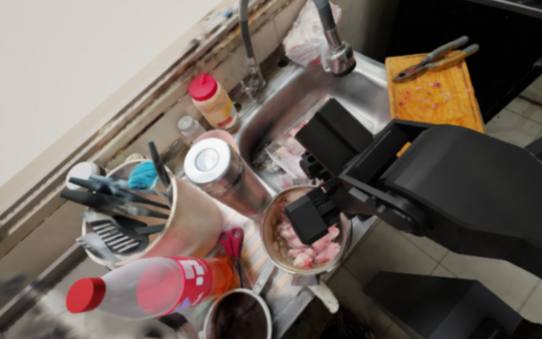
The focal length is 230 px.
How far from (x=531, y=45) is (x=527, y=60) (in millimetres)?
47

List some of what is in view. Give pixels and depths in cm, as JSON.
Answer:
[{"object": "utensil", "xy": [137, 210], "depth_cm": 43.6}, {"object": "blue brush", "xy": [142, 180], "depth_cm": 39.2}, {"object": "soda bottle", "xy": [157, 290], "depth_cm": 28.3}, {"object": "tap", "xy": [341, 58], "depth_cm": 37.5}, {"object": "thermos flask", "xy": [252, 196], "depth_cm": 40.1}]

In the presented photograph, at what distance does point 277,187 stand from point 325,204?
372 mm

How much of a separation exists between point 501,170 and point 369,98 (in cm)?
61.2

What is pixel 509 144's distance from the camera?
12.7cm

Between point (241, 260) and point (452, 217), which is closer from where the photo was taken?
point (452, 217)

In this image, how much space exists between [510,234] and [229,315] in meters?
0.46

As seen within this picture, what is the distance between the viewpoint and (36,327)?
421mm

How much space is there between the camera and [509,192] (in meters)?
0.12

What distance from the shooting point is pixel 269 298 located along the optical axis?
46.3cm

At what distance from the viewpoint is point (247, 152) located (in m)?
0.69

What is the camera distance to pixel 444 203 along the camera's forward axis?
0.409 ft

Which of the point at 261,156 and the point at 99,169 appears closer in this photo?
the point at 99,169

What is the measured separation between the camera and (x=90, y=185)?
0.40 m

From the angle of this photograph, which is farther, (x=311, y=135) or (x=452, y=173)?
(x=311, y=135)

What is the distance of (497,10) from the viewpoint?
23.60 inches

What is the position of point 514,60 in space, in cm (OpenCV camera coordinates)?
(73.6, -32.8, 65.5)

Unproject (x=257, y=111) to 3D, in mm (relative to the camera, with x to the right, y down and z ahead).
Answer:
(-35, -168, 660)
